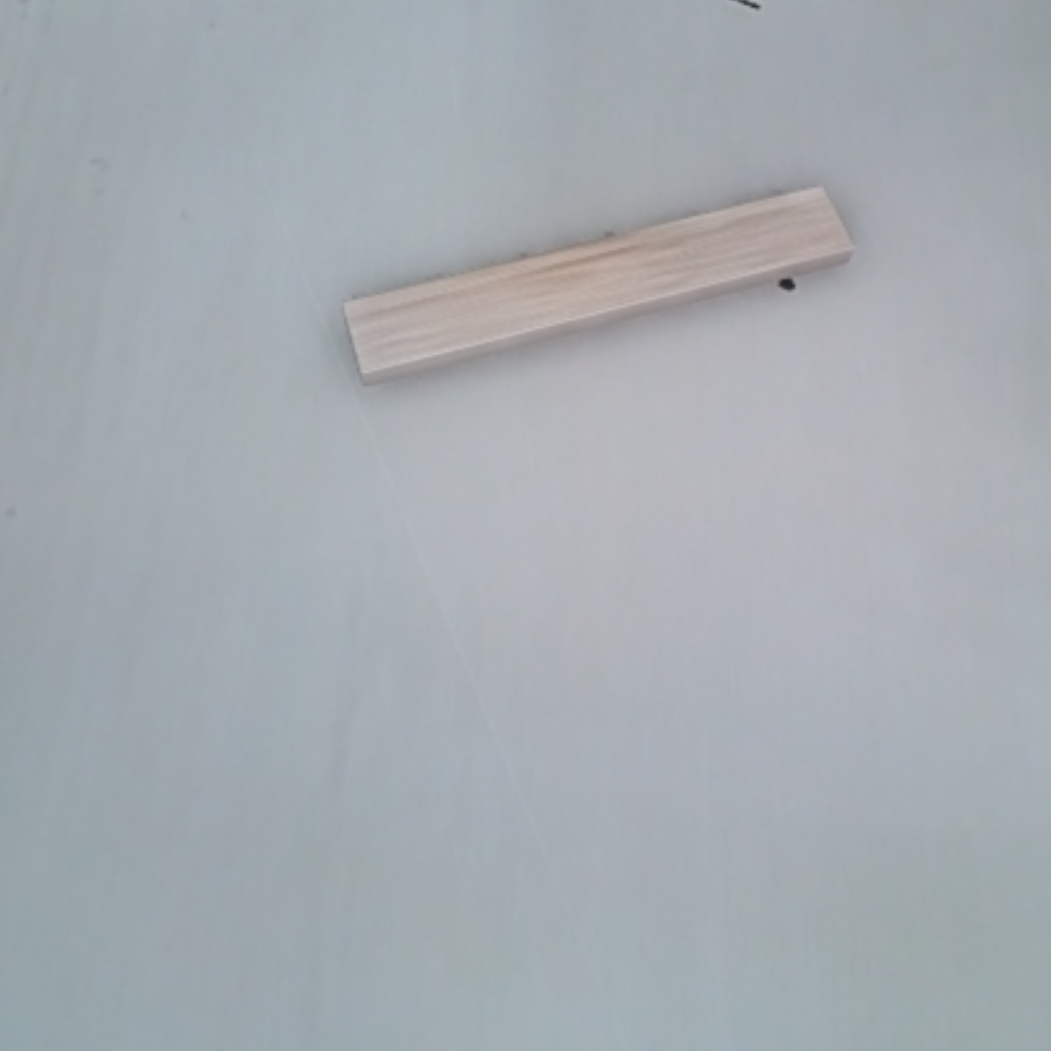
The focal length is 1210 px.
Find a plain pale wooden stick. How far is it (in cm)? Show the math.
Position in the image: (405, 340)
Endpoints: (352, 344), (842, 222)
Size in pixels = √((842 − 352)² + (344 − 222)²) = 505 px
Real size ≈ 10.8 cm
Distance = focal length × real size ÷ size in pixels = 1210 × 10.8 ÷ 505 = 25.9 cm
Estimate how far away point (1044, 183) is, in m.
0.281
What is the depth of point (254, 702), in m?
0.222
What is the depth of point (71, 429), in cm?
24.3
